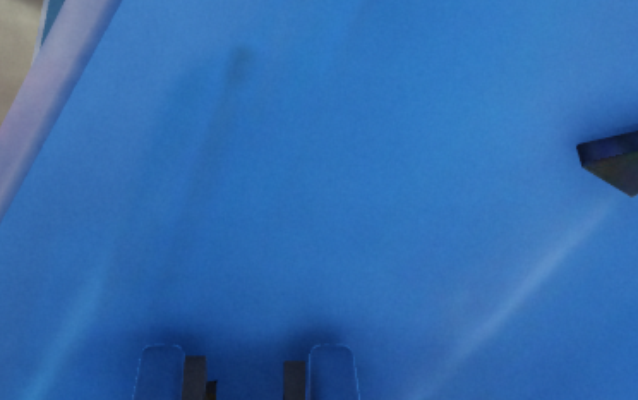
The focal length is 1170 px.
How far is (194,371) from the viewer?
0.109 metres

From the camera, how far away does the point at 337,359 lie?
0.109m

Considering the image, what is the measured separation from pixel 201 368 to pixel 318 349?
11 mm

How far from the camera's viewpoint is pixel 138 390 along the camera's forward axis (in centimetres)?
10.6

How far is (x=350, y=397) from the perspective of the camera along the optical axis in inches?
4.18

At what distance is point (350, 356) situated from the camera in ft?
0.362

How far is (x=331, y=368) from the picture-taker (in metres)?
0.108

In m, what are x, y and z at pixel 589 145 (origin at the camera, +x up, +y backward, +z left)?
(0.005, -0.098, -0.022)

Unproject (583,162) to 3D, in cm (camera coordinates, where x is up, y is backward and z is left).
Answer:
(0.3, -9.6, -2.2)

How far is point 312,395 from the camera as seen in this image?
0.351 ft

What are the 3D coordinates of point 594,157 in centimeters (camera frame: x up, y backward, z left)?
(0.4, -9.6, -2.3)

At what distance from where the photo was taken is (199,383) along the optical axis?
10.8cm

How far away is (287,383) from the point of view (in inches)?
4.27
